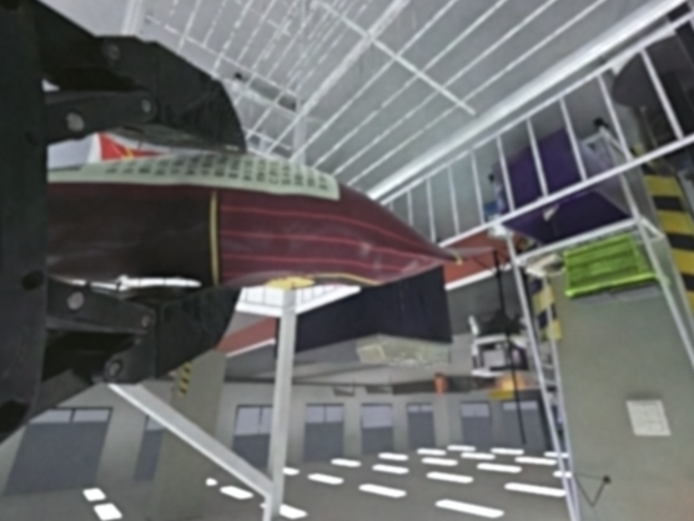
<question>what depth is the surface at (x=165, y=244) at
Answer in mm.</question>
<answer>About 148 millimeters from the camera.</answer>
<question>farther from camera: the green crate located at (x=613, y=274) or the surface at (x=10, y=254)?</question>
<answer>The green crate located at (x=613, y=274) sits farther back.</answer>
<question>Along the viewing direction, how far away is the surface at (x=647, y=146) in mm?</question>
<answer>Its depth is about 1264 millimeters.</answer>
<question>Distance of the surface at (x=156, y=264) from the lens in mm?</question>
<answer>Around 152 millimeters.</answer>
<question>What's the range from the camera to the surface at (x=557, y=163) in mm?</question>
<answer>I'd say 1322 millimeters.</answer>
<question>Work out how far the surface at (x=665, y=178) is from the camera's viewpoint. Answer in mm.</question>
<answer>The camera is 1345 millimeters from the surface at (x=665, y=178).</answer>
